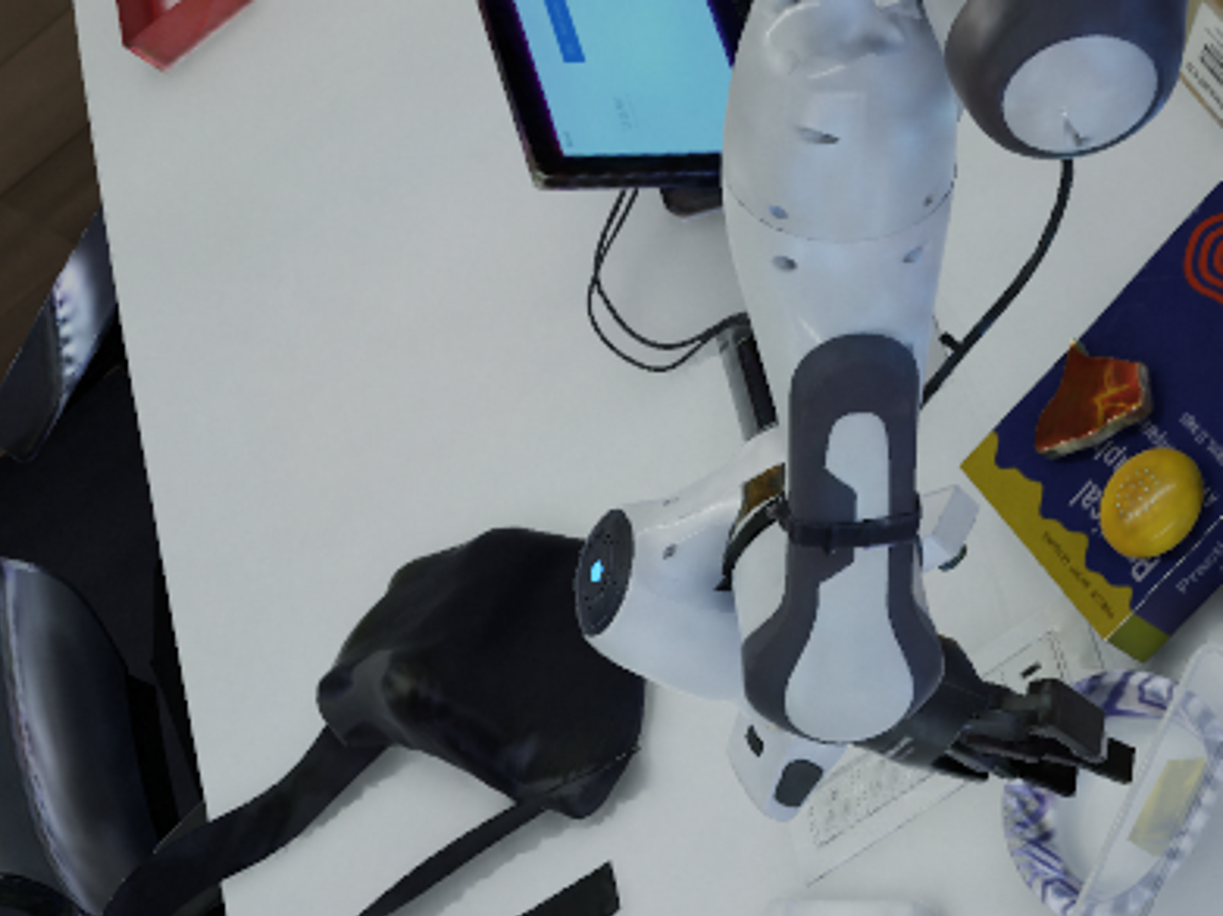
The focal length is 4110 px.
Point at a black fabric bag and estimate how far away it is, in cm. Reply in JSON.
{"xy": [508, 648], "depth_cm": 273.0}
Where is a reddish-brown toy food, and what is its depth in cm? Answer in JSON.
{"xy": [1102, 395], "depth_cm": 245.1}
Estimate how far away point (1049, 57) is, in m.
1.763
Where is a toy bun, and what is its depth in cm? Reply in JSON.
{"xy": [1146, 489], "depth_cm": 239.0}
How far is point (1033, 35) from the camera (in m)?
1.760
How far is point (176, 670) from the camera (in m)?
3.497
